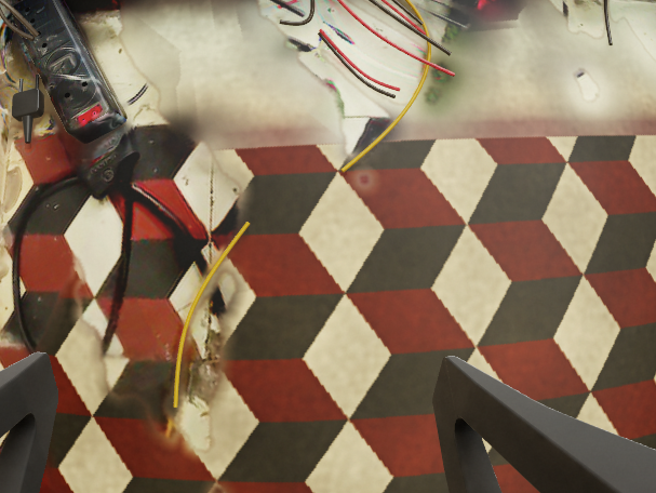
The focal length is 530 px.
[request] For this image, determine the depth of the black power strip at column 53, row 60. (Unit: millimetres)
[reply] 433
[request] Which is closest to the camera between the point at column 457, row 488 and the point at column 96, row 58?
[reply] point at column 457, row 488
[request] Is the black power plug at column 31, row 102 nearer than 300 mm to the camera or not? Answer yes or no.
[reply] no
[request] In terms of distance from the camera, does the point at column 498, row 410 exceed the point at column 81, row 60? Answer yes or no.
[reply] no
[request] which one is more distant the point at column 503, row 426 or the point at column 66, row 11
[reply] point at column 66, row 11
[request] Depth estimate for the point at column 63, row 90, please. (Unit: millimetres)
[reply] 426
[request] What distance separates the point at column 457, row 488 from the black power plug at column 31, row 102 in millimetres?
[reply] 493
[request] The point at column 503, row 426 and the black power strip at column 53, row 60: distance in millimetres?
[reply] 495
